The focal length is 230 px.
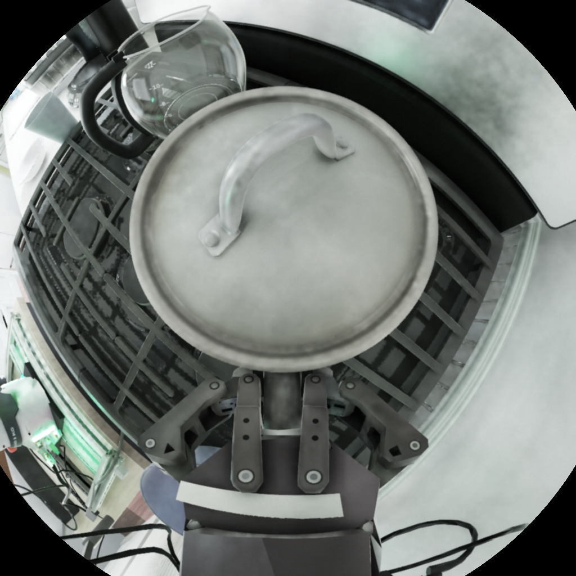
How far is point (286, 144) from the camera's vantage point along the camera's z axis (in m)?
0.07

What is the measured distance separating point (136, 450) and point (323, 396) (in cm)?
52.2

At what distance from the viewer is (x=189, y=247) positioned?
11.7cm

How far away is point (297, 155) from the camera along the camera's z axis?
114 millimetres

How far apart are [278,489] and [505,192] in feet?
1.19

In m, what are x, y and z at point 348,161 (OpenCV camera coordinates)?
(0.035, -0.073, 0.117)

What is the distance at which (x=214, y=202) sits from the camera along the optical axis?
0.11m

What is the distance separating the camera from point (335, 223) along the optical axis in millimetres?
113

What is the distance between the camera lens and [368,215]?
0.12 m

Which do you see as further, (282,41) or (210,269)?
(282,41)

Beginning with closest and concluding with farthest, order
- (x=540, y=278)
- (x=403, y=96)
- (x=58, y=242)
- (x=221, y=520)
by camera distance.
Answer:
(x=221, y=520) < (x=403, y=96) < (x=540, y=278) < (x=58, y=242)

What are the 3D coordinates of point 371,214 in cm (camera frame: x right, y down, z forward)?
(4.5, -4.0, 11.6)

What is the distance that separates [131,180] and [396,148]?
0.39m

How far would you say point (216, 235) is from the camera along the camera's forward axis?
11.0 cm

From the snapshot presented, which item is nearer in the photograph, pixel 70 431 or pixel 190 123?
pixel 190 123

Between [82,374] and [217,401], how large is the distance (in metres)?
0.28

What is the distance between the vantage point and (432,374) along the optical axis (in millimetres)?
220
